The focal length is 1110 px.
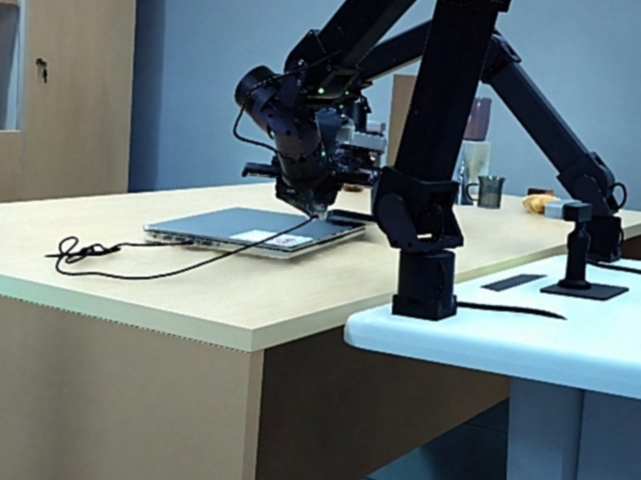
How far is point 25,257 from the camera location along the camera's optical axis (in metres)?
1.351

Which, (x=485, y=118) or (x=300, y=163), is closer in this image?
(x=300, y=163)

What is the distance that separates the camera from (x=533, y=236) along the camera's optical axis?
192.9cm

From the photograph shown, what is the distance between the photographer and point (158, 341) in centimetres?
113.7

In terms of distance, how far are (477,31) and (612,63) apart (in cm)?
206.5

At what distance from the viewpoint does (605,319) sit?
48.94 inches

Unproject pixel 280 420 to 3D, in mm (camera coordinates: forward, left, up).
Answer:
(1612, 59, -263)

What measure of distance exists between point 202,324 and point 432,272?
0.827 ft

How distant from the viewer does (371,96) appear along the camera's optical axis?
3.469 m

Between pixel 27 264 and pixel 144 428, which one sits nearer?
pixel 144 428

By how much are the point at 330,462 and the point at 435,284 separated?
2.203 ft

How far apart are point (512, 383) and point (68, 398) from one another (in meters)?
0.501

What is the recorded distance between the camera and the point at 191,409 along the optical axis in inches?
44.18

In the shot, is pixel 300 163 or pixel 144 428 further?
pixel 300 163

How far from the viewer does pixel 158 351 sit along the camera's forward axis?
1138 millimetres

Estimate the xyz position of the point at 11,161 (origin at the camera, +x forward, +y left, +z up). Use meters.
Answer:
(3.317, 0.929, 0.236)

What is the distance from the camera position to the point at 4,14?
3326 mm
